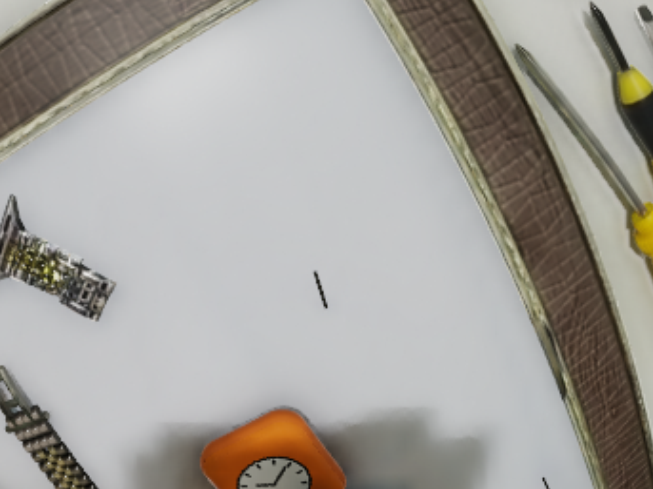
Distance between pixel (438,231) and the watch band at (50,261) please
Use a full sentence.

The estimated distance from the watch band at (50,261) to pixel (438,231) is 0.113 meters.

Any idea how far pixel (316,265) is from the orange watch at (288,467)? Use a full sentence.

Between pixel (316,265) and the orange watch at (288,467), the distance is 0.063 meters.

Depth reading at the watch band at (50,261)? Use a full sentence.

The picture puts the watch band at (50,261) at a depth of 0.141 meters.

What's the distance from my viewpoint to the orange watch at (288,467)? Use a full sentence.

Looking through the camera, the orange watch at (288,467) is about 0.157 meters away.

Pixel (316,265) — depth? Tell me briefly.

Measured from the camera, pixel (316,265) is 0.156 meters away.

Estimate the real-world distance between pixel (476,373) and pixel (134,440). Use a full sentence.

Measured point to point, pixel (476,373) and pixel (134,440) are 0.112 meters apart.

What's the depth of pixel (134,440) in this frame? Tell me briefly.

The z-distance from the camera to pixel (134,440) is 0.161 meters.

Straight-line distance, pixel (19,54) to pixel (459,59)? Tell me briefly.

Straight-line distance, pixel (19,54) to pixel (459,59): 0.123 meters.

